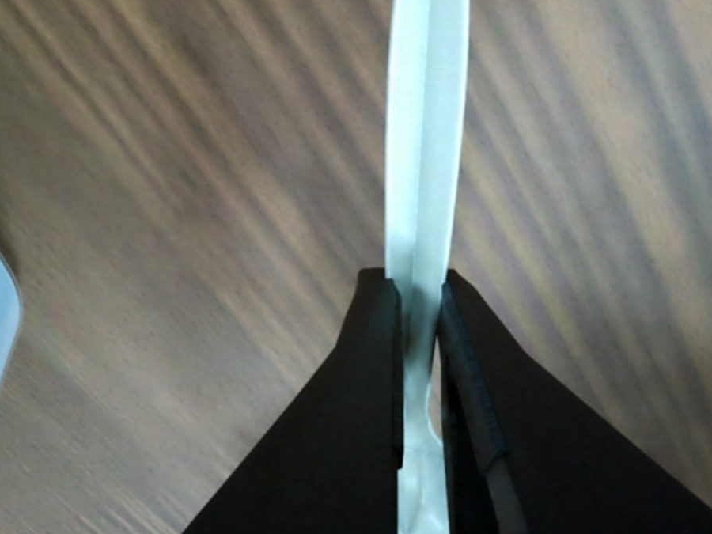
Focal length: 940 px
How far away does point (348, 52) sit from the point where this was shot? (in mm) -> About 192 millimeters from the camera.
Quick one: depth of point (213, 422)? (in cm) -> Roughly 24.9 centimeters.
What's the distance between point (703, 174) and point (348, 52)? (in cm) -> The distance is about 8.4 centimeters.
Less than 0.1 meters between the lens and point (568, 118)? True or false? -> false
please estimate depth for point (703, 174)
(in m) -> 0.210 meters or so.
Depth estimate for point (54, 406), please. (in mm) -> Close to 244 millimeters.
